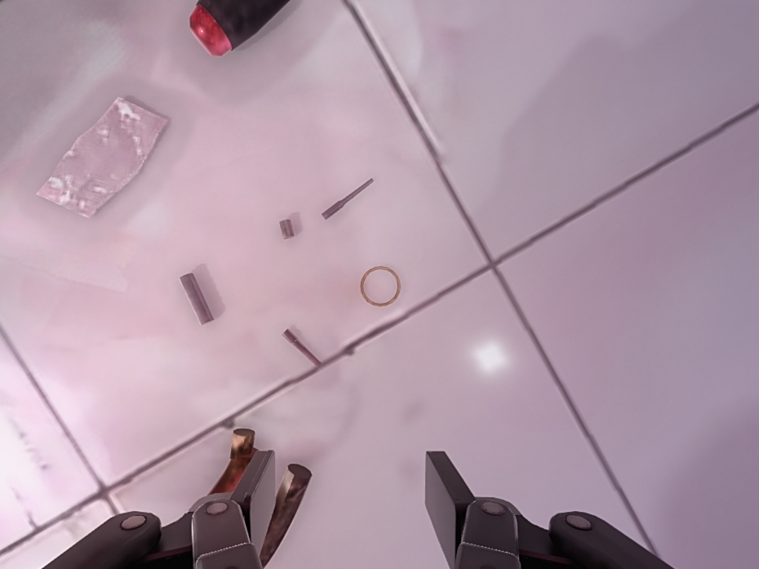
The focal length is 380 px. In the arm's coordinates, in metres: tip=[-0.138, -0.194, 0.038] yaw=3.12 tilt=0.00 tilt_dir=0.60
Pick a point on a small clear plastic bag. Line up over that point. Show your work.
Small clear plastic bag: pixel (84, 192)
Spot straight below the gripper: (346, 399)
Offset right in the picture ~ -0.166 m
Offset up in the picture ~ 0.133 m
Picture right, in the arm's axes = (cos(yaw), sin(yaw)) = (cos(3.12), sin(3.12)) = (-1.000, 0.022)
Picture up, in the arm's axes = (-sin(yaw), cos(yaw)) = (-0.022, -1.000)
Move = offset right * picture right + offset up * picture up = -0.166 * (-1.000, 0.022) + 0.133 * (-0.022, -1.000) = (0.163, -0.137) m
Goal = tip + move = (-0.138, -0.194) + (0.163, -0.137) = (0.025, -0.331) m
Distance to move = sqrt(0.163**2 + (-0.137)**2) = 0.213 m
Lined up before moving (within 0.02 m)? 0.213 >= 0.02, so no
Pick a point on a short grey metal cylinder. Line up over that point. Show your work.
Short grey metal cylinder: pixel (189, 287)
Spot straight below the gripper: (346, 399)
Offset right in the picture ~ -0.098 m
Offset up in the picture ~ 0.073 m
Picture right, in the arm's axes = (cos(yaw), sin(yaw)) = (cos(3.12), sin(3.12)) = (-1.000, 0.022)
Picture up, in the arm's axes = (-sin(yaw), cos(yaw)) = (-0.022, -1.000)
Move = offset right * picture right + offset up * picture up = -0.098 * (-1.000, 0.022) + 0.073 * (-0.022, -1.000) = (0.096, -0.075) m
Goal = tip + move = (-0.138, -0.194) + (0.096, -0.075) = (-0.042, -0.269) m
Distance to move = sqrt(0.096**2 + (-0.075)**2) = 0.122 m
Lined up before moving (within 0.02 m)? 0.122 >= 0.02, so no
